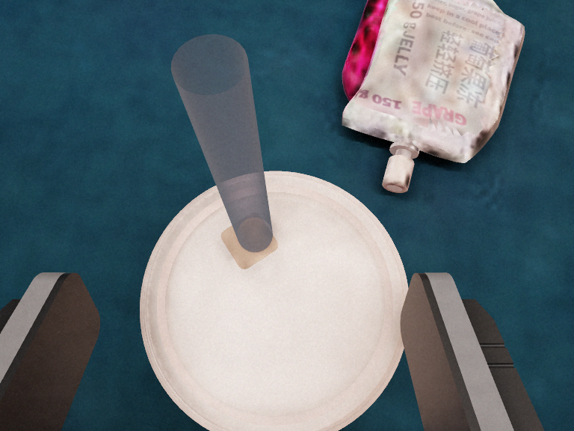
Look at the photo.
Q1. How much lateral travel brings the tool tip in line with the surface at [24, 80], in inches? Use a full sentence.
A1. The left-right offset of the surface at [24, 80] with respect to the end effector is 6.4 inches to the left.

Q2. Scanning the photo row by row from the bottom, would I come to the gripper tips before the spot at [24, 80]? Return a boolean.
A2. True.

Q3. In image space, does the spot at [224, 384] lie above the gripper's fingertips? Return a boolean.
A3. False.

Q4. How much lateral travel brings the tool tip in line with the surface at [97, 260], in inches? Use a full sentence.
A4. The left-right offset of the surface at [97, 260] with respect to the end effector is 4.0 inches to the left.

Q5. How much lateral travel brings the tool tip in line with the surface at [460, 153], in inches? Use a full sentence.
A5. The left-right offset of the surface at [460, 153] with respect to the end effector is 4.3 inches to the right.

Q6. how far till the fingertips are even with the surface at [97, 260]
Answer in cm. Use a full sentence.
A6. Counting only the direction the gripper points, the surface at [97, 260] is ahead of the jaw tips by 10.1 centimeters.

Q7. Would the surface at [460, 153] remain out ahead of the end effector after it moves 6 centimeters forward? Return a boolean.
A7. True

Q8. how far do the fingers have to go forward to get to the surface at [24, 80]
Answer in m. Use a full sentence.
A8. Ignoring sideways offset, the surface at [24, 80] is ahead of the fingertips along the gripper's pointing direction by 0.197 meters.

